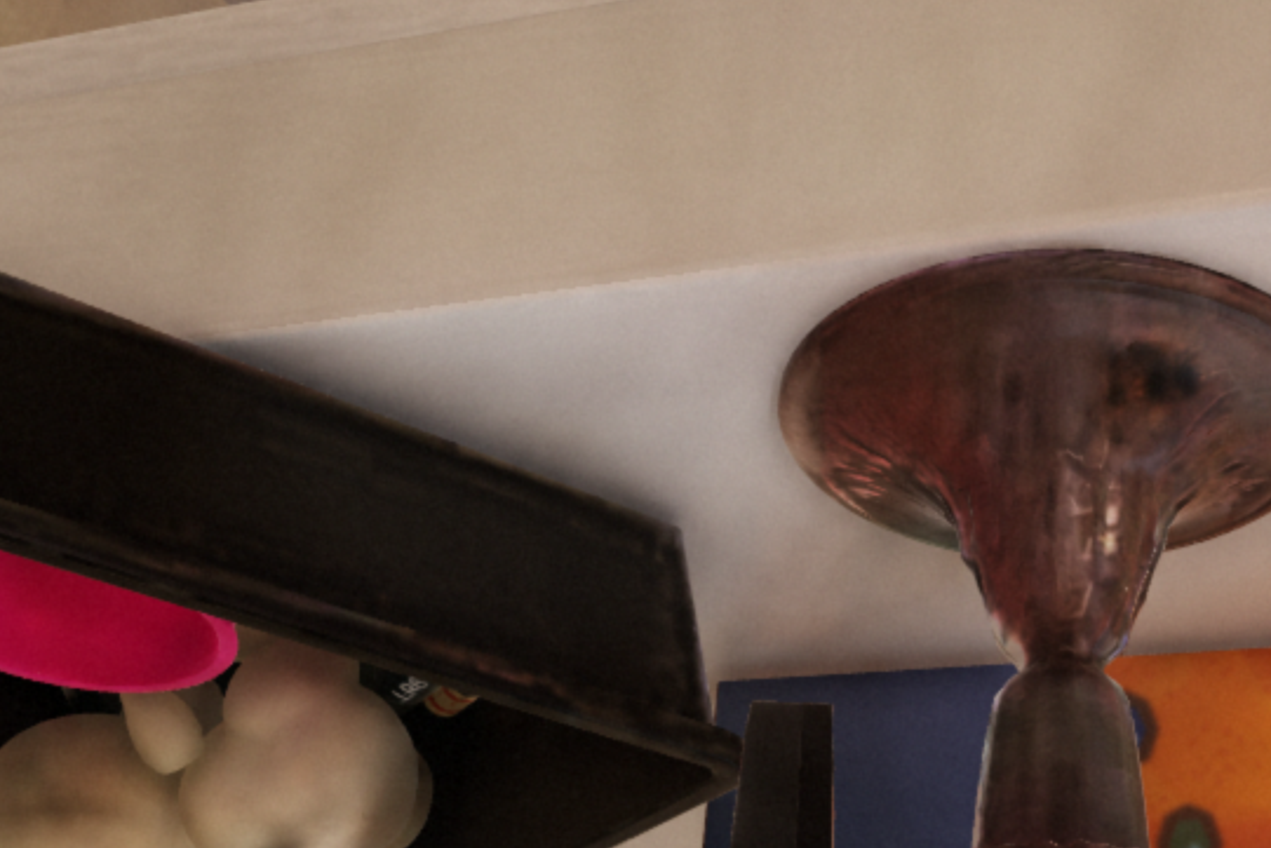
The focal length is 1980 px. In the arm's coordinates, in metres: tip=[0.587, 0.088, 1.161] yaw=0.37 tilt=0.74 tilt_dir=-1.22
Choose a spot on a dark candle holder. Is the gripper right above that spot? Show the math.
Dark candle holder: pixel (962, 414)
Going straight down, the gripper lands: above the picture
Gap right in the picture ≈ -0.005 m
Gap up in the picture ≈ -0.106 m
Picture right, in the arm's axes = (cos(yaw), sin(yaw)) = (cos(0.37), sin(0.37)) = (0.932, 0.362)
Picture up, in the arm's axes = (-sin(yaw), cos(yaw)) = (-0.362, 0.932)
Move = gap right · picture right + gap up · picture up = -0.005 · (0.932, 0.362) + (-0.106) · (-0.362, 0.932) = (0.034, -0.101) m
Target = tip + move = (0.587, 0.088) + (0.034, -0.101) = (0.621, -0.013) m
Distance to move = √(0.034² + (-0.101)²) = 0.107 m
Lined up (within 0.02 m)? 0.107 ≥ 0.02, so no
